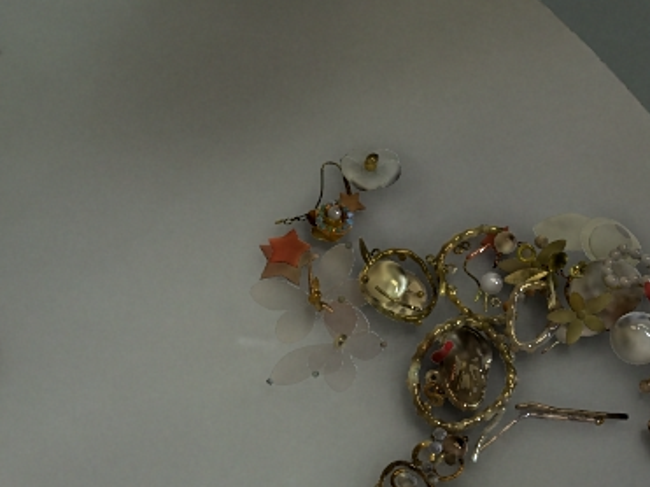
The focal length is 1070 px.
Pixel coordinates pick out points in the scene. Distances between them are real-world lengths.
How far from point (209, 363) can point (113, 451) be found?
4.0 centimetres

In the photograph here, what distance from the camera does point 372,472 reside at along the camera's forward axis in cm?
31.8

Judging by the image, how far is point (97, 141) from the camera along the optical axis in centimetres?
38.1

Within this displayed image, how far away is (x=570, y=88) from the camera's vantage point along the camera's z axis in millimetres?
387

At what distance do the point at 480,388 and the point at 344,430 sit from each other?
0.141 ft

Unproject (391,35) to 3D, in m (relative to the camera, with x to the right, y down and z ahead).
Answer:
(0.024, -0.076, 0.401)

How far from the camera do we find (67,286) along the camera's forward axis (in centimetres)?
35.1

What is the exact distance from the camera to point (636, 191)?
14.36 inches

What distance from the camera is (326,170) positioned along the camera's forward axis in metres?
0.372

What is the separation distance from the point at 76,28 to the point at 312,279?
144 millimetres

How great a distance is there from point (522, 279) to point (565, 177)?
0.151 ft

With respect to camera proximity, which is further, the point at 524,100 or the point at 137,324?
the point at 524,100

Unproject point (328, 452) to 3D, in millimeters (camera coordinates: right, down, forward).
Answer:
(1, 63, 321)

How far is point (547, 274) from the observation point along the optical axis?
13.52 inches

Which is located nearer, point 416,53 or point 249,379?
point 249,379

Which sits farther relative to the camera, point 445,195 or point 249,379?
point 445,195

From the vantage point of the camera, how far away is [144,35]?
404 millimetres
